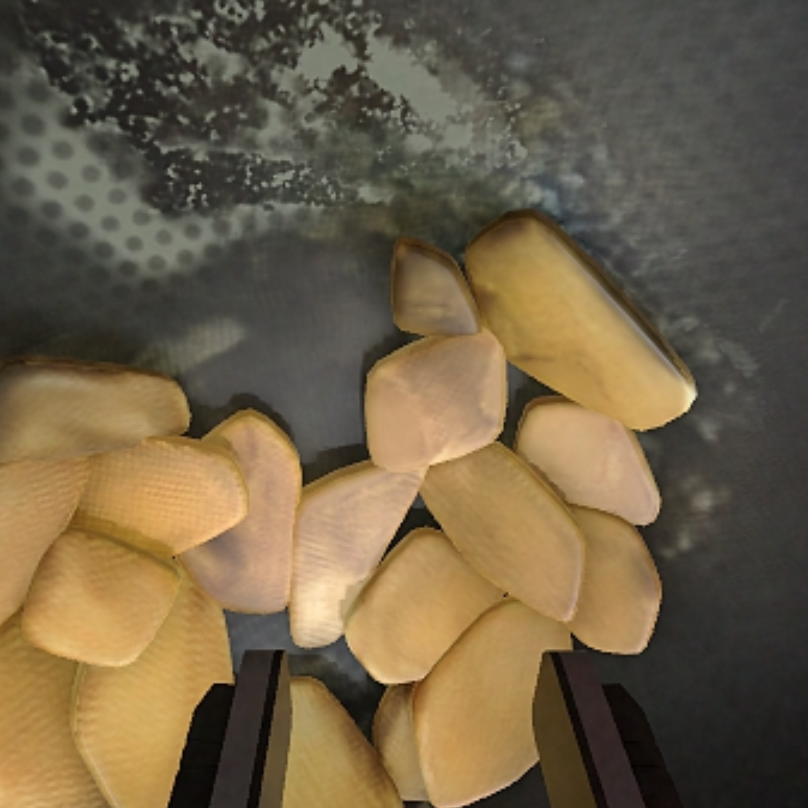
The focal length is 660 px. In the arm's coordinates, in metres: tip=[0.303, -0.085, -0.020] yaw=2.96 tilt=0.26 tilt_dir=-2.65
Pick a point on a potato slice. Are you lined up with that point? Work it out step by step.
Potato slice: pixel (456, 380)
Where the gripper would land: (342, 498)
Error right in the image ≈ 0.029 m
Error up in the image ≈ 0.035 m
Image right, in the arm's axes = (cos(yaw), sin(yaw)) = (cos(2.96), sin(2.96)) = (-0.984, 0.181)
Image up, in the arm's axes = (-sin(yaw), cos(yaw)) = (-0.181, -0.984)
Move = error right × image right + error up × image up = 0.029 × (-0.984, 0.181) + 0.035 × (-0.181, -0.984) = (-0.035, -0.029) m
Target = tip + move = (0.303, -0.085) + (-0.035, -0.029) = (0.268, -0.114) m
Distance to move = √((-0.035)² + (-0.029)²) = 0.045 m
Lined up (within 0.02 m)? 0.045 ≥ 0.02, so no
